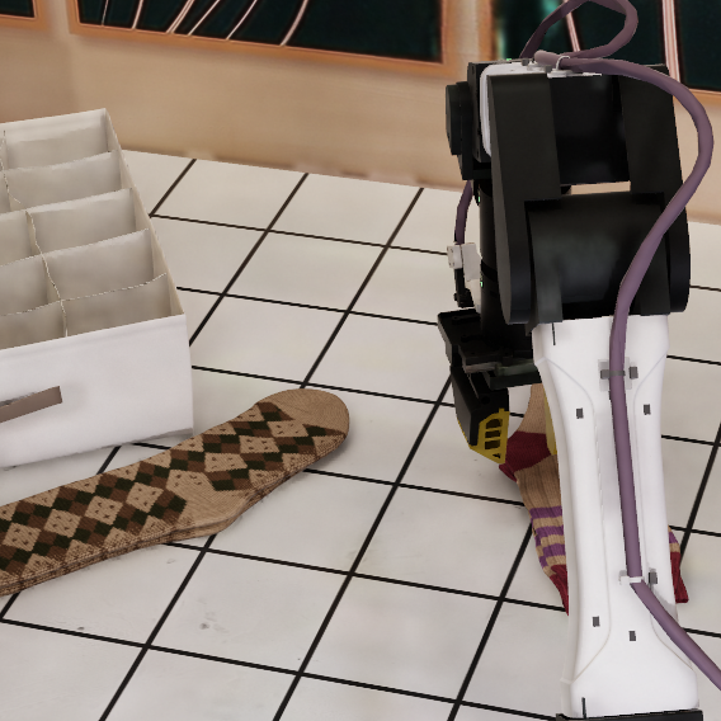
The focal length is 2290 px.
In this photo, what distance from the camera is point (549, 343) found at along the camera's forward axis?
3.658ft

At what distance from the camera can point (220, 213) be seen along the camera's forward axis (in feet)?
6.094

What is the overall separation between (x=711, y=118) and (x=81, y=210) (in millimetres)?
490

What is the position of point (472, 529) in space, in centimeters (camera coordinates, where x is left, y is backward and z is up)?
(-7.3, -149.4, -11.1)

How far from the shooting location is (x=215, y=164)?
6.325 feet

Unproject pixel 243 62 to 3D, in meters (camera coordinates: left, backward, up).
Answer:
(0.095, -1.879, 0.242)

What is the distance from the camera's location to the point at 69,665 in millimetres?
1397

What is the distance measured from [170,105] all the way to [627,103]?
2.772ft

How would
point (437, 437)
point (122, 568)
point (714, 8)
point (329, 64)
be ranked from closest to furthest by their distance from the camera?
point (122, 568), point (437, 437), point (714, 8), point (329, 64)

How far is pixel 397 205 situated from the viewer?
6.100 ft

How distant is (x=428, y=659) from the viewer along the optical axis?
1388 mm

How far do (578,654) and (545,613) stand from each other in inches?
12.40

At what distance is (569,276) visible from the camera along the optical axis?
111.5cm

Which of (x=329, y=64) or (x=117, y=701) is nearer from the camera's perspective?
(x=117, y=701)

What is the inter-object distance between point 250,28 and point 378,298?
0.271 metres

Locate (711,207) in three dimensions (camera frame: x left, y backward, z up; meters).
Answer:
(-0.279, -1.819, 0.122)

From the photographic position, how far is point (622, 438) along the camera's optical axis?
1.102m

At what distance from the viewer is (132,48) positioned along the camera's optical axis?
190.5 cm

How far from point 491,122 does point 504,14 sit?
0.655 meters

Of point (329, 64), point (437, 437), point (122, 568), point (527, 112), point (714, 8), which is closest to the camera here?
point (527, 112)

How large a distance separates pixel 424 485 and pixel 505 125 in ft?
1.493

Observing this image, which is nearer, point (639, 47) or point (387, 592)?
point (387, 592)
